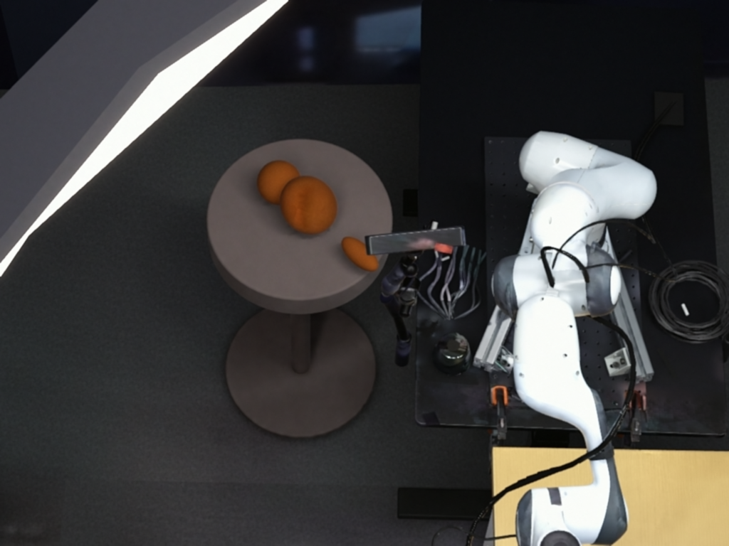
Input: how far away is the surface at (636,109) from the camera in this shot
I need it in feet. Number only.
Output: 12.9
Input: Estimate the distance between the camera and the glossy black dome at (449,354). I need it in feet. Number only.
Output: 11.8
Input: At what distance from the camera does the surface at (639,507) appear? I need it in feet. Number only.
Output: 11.6
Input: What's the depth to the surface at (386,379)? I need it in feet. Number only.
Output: 14.6
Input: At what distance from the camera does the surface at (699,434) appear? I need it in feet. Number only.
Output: 11.8
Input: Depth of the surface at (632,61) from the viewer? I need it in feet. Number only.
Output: 13.1
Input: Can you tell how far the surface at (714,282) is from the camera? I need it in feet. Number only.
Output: 12.3
